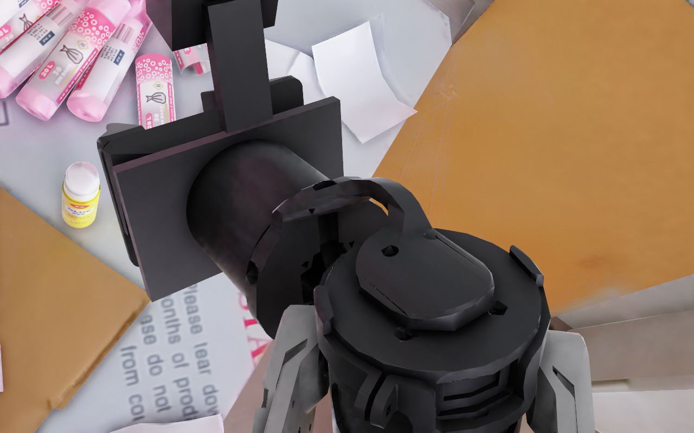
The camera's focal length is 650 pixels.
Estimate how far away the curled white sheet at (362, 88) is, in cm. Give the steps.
Physical size ≈ 10.4 cm
Edge pixels: (335, 36), (385, 130)
Size in pixels = √((385 - 335)² + (130 - 36)²) = 106 px
Distance = focal length · physical size / size in pixels = 650 · 10.4 / 106 = 63.8 cm
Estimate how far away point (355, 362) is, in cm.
16.7
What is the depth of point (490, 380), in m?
0.172
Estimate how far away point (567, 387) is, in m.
0.187
